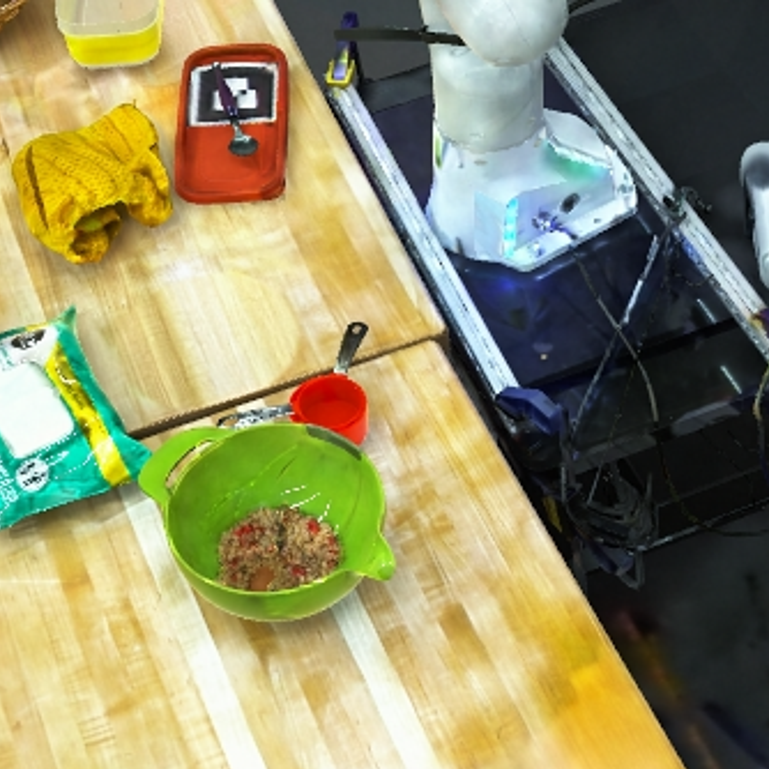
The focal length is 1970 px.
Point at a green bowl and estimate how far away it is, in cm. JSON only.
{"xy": [337, 498], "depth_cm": 174.8}
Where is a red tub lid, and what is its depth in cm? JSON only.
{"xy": [263, 74], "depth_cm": 215.7}
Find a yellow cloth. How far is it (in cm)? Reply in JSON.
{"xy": [84, 217], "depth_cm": 201.8}
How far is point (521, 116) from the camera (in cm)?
192.8
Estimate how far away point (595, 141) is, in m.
2.051
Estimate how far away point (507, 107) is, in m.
1.911
